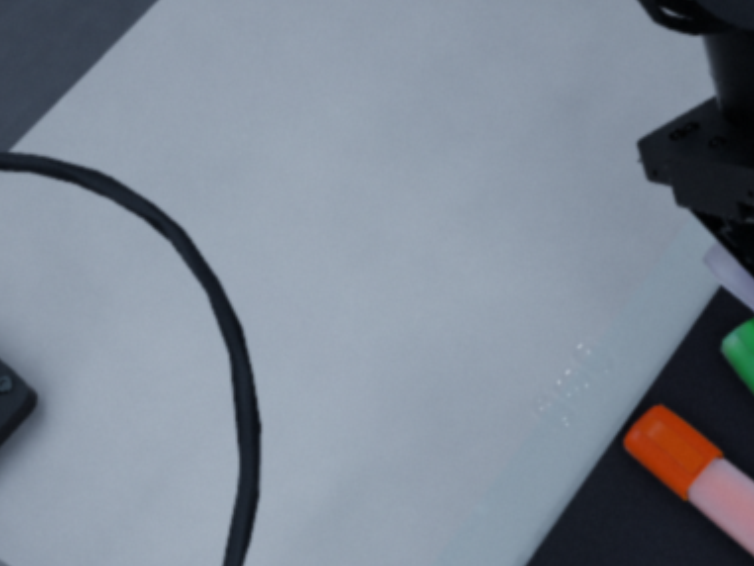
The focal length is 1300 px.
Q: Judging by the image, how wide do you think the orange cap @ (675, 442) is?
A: 0.036 m.
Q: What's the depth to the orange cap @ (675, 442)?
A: 0.557 m.
